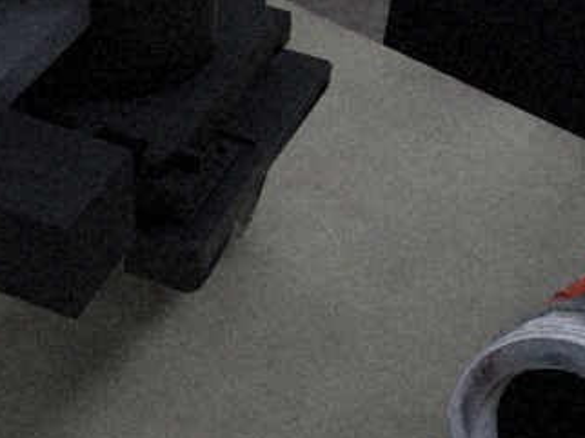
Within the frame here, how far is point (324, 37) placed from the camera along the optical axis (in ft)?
1.590

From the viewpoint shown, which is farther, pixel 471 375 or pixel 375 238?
pixel 375 238

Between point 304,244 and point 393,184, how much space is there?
0.051m

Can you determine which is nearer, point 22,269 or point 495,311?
point 22,269

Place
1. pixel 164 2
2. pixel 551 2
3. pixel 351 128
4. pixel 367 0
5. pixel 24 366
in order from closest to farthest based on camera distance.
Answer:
pixel 164 2, pixel 24 366, pixel 351 128, pixel 551 2, pixel 367 0

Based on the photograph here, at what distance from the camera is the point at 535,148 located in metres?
0.438

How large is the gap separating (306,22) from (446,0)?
106 mm

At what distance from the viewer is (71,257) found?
0.627 ft

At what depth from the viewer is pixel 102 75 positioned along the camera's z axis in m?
0.258

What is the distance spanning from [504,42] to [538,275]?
206 mm

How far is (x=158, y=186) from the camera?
251 mm

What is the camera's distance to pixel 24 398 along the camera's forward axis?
0.325 meters

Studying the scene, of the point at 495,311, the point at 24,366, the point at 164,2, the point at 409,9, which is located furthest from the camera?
the point at 409,9

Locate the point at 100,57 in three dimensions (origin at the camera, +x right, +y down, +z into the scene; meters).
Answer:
(-0.047, -0.040, 0.255)

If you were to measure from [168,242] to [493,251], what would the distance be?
174 millimetres

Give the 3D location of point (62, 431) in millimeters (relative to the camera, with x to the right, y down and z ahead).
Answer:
(-71, 66, 317)

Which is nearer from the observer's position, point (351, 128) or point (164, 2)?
point (164, 2)

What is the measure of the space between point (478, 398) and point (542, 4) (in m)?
0.368

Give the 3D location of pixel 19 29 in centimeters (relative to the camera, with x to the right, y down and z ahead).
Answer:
(-6.1, -4.2, 23.0)

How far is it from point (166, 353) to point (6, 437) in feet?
0.190

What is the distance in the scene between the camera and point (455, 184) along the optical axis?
1.367ft

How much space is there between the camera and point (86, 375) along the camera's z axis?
1.094 feet

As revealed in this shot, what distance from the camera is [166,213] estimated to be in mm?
256
